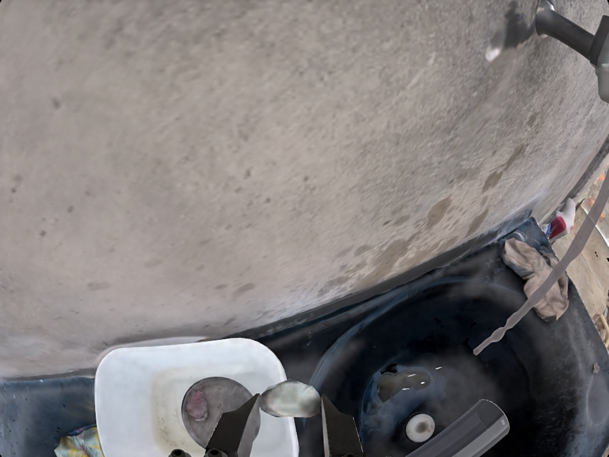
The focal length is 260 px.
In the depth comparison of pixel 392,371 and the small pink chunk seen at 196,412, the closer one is the small pink chunk seen at 196,412.
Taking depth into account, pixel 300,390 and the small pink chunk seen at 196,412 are 181 millimetres apart.
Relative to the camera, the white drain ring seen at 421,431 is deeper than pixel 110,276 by 239 millimetres.
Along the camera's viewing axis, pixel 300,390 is 127 millimetres out.
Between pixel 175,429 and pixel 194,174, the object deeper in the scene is pixel 175,429.
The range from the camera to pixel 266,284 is 186 millimetres.
